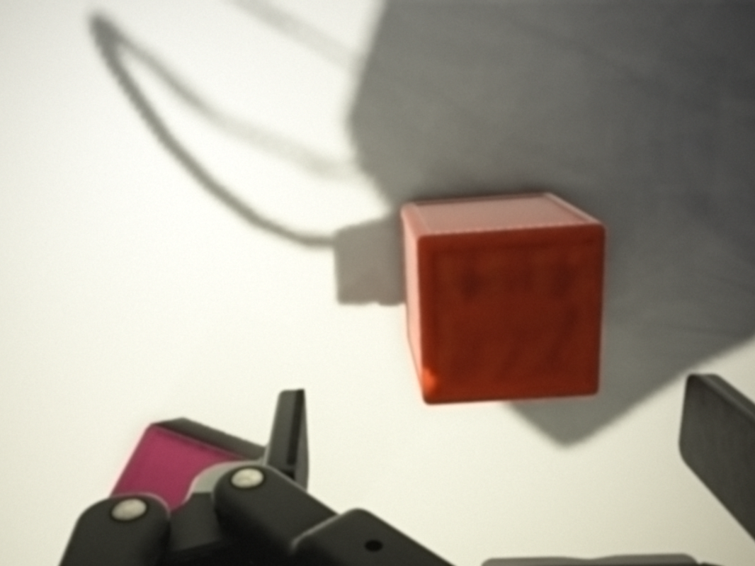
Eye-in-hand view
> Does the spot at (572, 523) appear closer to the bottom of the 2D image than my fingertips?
Yes.
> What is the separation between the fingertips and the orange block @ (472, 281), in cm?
That's about 3.6 centimetres.
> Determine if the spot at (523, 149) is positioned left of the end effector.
No
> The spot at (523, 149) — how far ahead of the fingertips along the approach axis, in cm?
About 8.1 centimetres along the axis.
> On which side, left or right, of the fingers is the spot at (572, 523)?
Right, as far as I can tell.
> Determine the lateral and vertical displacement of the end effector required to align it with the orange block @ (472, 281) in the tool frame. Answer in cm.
Move the gripper 0.2 centimetres right and 2.0 centimetres up.
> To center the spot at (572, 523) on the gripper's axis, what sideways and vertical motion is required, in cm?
Aligning the claw with the spot at (572, 523) in the tool frame takes 5.9 centimetres right and 9.8 centimetres down.
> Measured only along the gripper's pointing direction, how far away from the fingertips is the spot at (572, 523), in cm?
8.3 centimetres or so.
